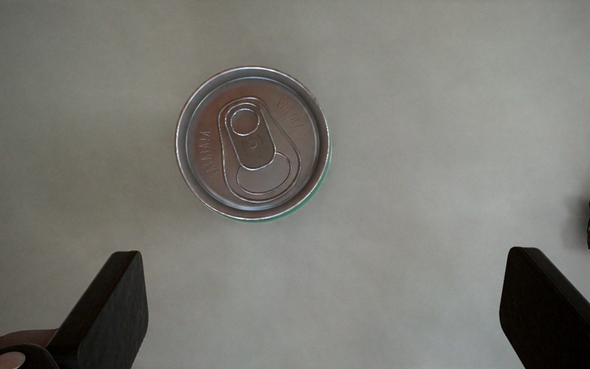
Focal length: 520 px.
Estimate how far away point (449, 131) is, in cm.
28.5
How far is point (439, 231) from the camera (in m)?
0.283
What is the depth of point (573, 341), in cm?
9.2
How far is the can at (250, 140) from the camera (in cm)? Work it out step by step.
Real size ≈ 5.5 cm
Opposite edges: (197, 87), (309, 200)
Size in pixels = √((309 − 197)² + (200 − 87)²) = 159 px
Distance from the camera = focal length × real size ÷ size in pixels = 520 × 5.5 ÷ 159 = 18.0 cm
